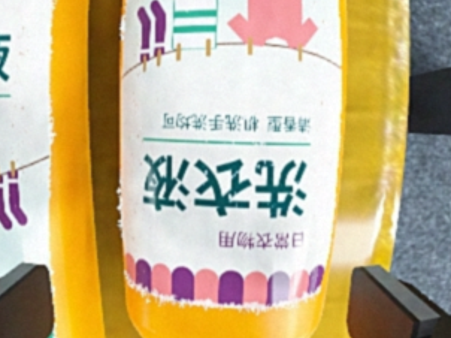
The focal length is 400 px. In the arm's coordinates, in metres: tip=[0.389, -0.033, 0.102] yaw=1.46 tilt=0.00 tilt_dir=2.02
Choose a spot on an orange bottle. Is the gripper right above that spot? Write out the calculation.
Orange bottle: pixel (226, 20)
Where the gripper would land: (200, 277)
Gap right in the image ~ 0.008 m
Gap up in the image ~ 0.081 m
Image right, in the arm's axes = (cos(yaw), sin(yaw)) = (cos(1.46), sin(1.46)) = (0.111, 0.994)
Image up, in the arm's axes = (-sin(yaw), cos(yaw)) = (-0.994, 0.111)
Move = gap right * image right + gap up * image up = 0.008 * (0.111, 0.994) + 0.081 * (-0.994, 0.111) = (-0.080, 0.017) m
New position = tip + move = (0.389, -0.033) + (-0.080, 0.017) = (0.309, -0.016) m
Distance to move = sqrt((-0.080)**2 + 0.017**2) = 0.082 m
Lined up (within 0.02 m)? 0.082 >= 0.02, so no
